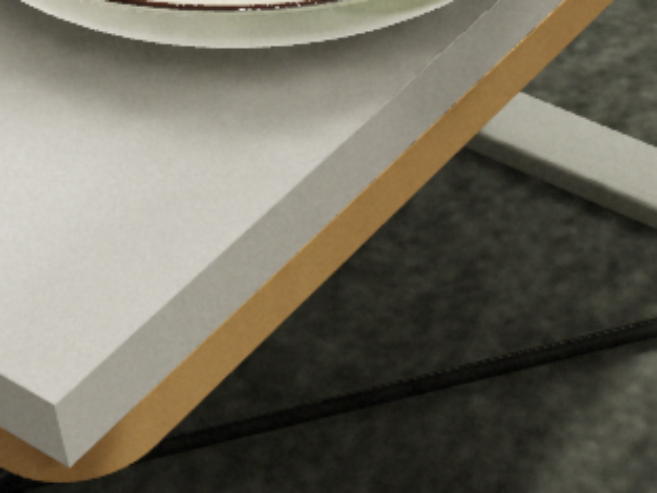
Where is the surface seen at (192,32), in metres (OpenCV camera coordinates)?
(-0.030, -0.047, 0.383)

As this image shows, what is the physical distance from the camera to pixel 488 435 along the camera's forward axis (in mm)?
1121

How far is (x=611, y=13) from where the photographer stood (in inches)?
57.38

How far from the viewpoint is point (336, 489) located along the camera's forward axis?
1.092 meters

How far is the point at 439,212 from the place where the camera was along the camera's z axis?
1282 mm

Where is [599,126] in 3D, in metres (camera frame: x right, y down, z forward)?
(0.207, -0.091, 1.305)

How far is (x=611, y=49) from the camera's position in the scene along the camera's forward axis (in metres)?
1.421

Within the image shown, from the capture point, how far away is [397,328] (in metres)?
1.196

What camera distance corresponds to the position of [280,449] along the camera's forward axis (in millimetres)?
1119

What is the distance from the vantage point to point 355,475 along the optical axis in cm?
110.1

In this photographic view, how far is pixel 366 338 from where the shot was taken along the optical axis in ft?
3.904
